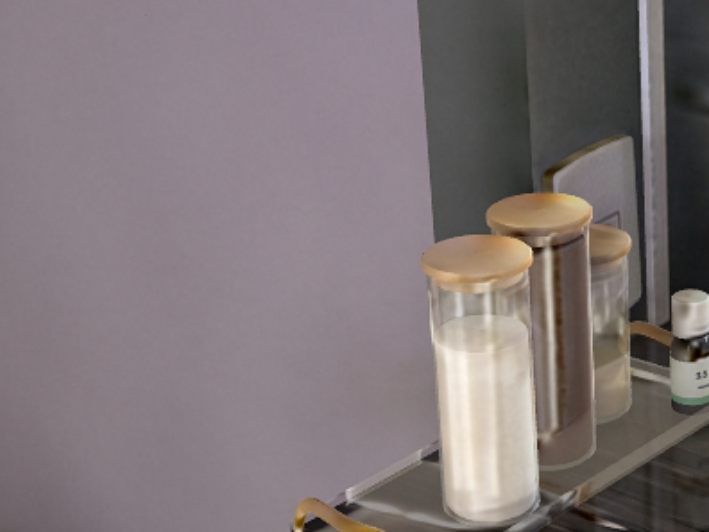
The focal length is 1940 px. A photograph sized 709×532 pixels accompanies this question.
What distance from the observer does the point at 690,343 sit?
118.8 centimetres

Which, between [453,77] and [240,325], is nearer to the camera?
[453,77]

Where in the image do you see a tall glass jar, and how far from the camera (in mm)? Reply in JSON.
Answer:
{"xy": [491, 337], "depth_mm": 1047}

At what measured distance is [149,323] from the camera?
156.2 centimetres

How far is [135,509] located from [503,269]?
0.717 meters

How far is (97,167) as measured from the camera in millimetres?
1545

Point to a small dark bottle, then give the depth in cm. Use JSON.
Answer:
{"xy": [684, 387], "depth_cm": 119.8}

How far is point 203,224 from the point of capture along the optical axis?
57.85 inches

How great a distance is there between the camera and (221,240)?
1.460 meters

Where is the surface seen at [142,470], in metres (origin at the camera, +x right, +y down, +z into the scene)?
(-0.179, 0.172, 1.638)

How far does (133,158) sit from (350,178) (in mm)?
242

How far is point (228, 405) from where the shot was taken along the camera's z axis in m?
1.520

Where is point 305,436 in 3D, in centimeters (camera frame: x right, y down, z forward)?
(-3.7, 12.8, 146.2)

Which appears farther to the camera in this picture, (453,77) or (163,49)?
(163,49)

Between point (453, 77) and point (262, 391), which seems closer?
point (453, 77)

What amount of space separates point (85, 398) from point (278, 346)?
28.3cm

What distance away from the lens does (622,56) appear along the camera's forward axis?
49.11 inches

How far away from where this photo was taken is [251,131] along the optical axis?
1393 millimetres

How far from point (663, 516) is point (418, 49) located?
34.7 centimetres
